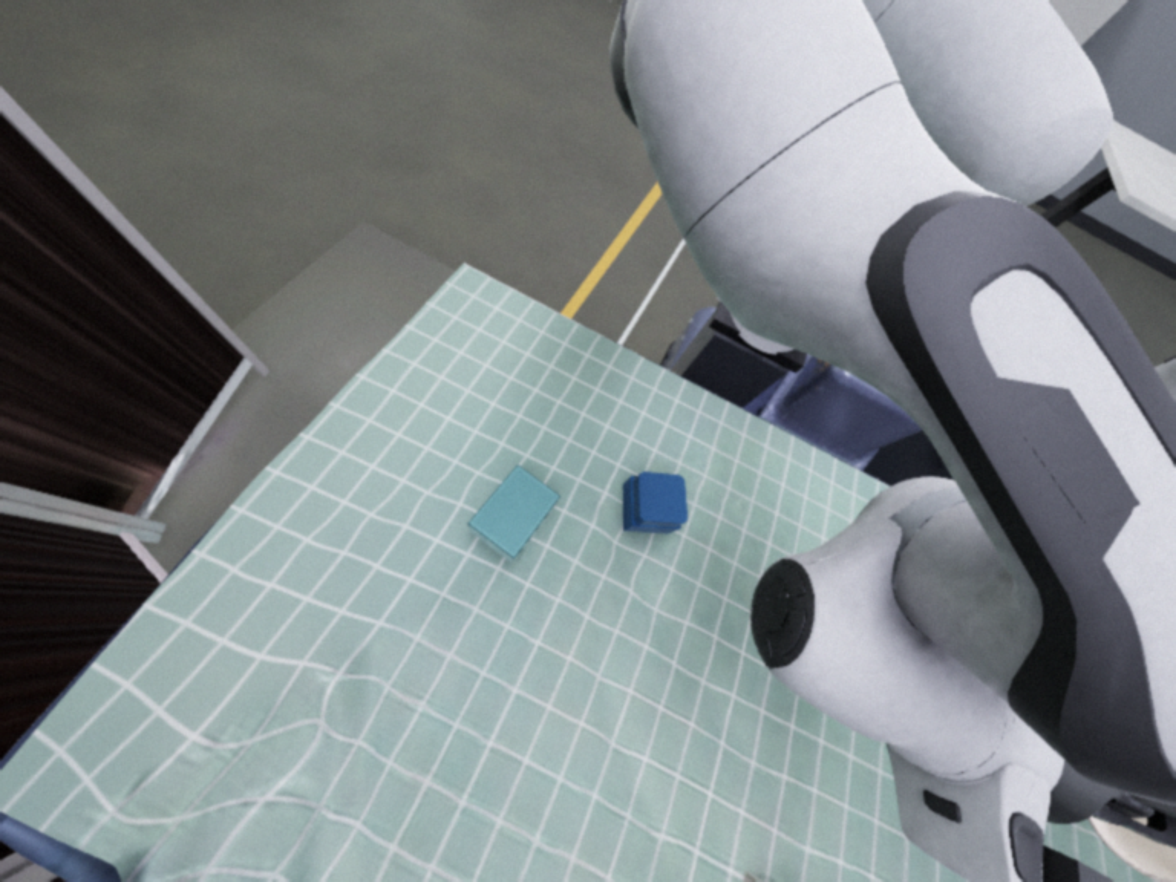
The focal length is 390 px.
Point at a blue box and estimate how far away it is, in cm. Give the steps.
Pixel: (642, 501)
Edge pixels: (623, 503), (687, 503)
Span in pixels = 687 - 623 = 64 px
True span ~ 7.9 cm
Depth = focal length * true span / span in pixels = 390 * 7.9 / 64 = 48.1 cm
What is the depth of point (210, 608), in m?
0.374
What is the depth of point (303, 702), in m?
0.354
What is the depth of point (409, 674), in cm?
38.8
